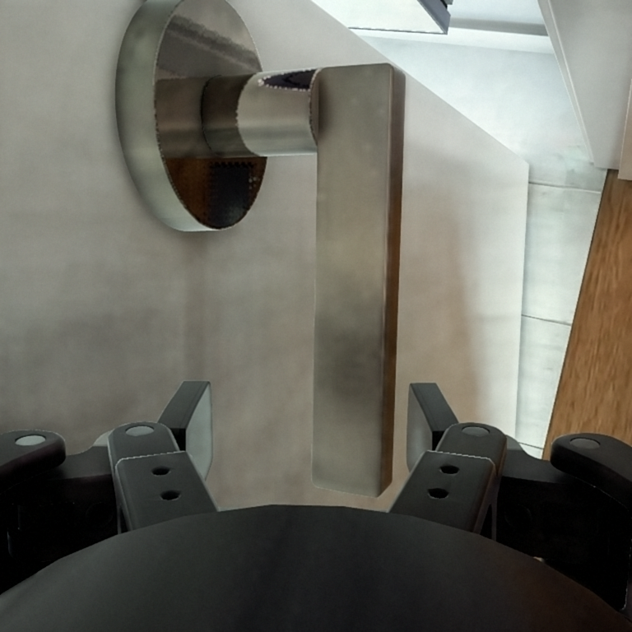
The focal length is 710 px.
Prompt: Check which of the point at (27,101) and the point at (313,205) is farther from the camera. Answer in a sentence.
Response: My answer is the point at (313,205).

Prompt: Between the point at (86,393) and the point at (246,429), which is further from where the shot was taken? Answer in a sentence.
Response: The point at (246,429) is further.

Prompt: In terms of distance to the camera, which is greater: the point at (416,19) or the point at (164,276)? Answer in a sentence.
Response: The point at (416,19) is further away.

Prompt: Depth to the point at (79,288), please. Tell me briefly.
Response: 6.9 inches from the camera.

